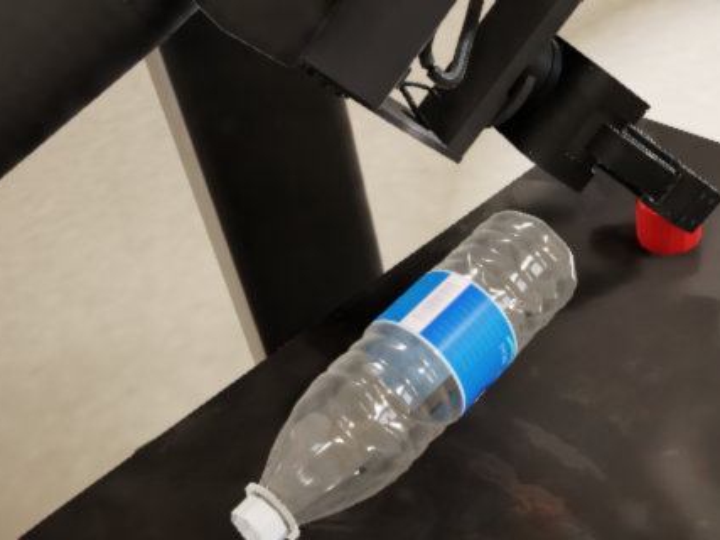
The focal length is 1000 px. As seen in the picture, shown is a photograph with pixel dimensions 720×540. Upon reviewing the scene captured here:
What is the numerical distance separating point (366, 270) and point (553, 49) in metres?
0.577

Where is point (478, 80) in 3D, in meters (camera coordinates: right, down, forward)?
(0.055, -0.089, 0.467)

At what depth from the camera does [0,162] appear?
16.69 inches

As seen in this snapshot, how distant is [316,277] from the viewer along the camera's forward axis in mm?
1009

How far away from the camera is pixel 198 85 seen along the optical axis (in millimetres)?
847

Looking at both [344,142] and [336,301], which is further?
[336,301]

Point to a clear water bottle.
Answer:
[447, 314]

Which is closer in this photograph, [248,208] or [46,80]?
[46,80]

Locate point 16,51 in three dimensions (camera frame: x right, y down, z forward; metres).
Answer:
(-0.134, -0.085, 0.391)

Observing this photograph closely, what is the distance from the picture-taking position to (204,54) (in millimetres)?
835

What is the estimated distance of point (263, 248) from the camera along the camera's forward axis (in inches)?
37.96

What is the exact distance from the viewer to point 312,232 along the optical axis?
97.7 centimetres

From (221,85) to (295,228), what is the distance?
17.2 centimetres

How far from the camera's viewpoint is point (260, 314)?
3.308ft

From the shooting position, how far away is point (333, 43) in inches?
16.59

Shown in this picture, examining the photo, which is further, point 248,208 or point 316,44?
point 248,208

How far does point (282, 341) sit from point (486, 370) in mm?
570

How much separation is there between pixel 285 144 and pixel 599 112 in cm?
48.1
